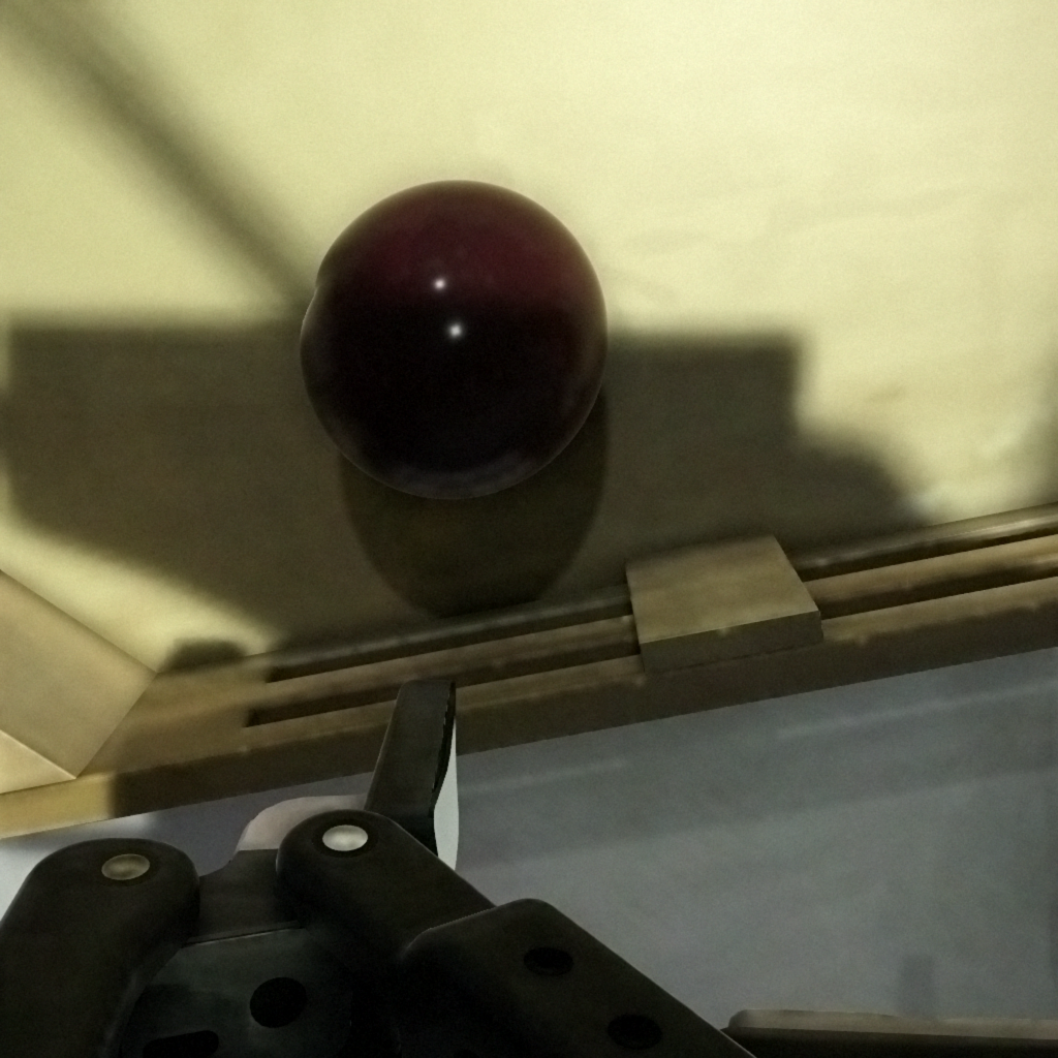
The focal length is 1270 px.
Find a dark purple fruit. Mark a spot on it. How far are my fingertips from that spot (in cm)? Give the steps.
Where the fingertips would meet: at (763, 721), depth ≈ 17.1 cm
Dark purple fruit: at (463, 290), depth ≈ 19.5 cm
Forward = object depth − fingertip depth = 19.5 − 17.1 = 2.4 cm
Right of the fingertips ≈ -4.2 cm
Down from the fingertips ≈ -6.3 cm
Total distance = √(forward² + right² + down²) = √(2.4² + (-4.2)² + (-6.3)²) = 7.9 cm
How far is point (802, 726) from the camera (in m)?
0.271
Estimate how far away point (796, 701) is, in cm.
27.0
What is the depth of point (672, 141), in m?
0.235
